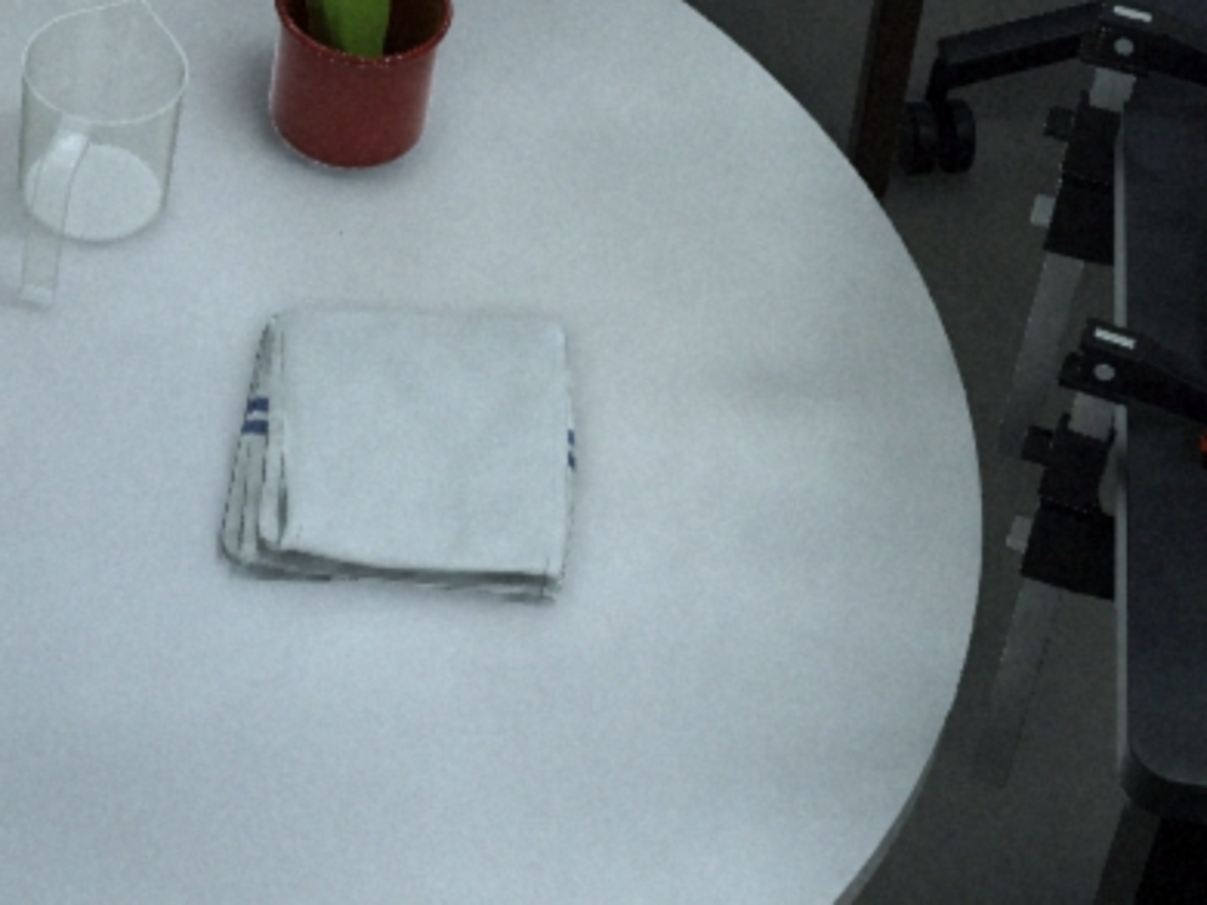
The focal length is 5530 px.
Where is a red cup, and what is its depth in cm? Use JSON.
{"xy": [347, 134], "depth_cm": 274.5}
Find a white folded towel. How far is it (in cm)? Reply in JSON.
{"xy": [473, 437], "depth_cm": 263.1}
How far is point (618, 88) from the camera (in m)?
2.849
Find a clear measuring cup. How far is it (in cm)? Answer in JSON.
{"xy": [72, 186], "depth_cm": 267.1}
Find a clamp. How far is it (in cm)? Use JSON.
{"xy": [1072, 480], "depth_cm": 244.6}
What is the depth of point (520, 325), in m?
2.691
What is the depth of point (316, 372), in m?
2.641
